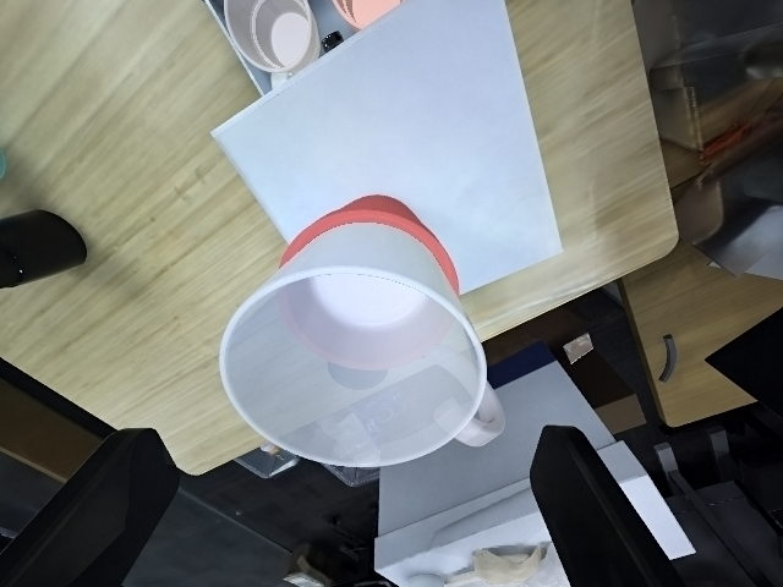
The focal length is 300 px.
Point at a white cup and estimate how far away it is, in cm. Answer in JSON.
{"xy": [359, 365], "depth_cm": 13.6}
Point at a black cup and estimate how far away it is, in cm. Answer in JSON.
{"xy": [25, 245], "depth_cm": 31.8}
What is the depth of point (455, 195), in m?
0.18
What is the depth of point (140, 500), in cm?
6.3
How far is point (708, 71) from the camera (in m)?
0.34
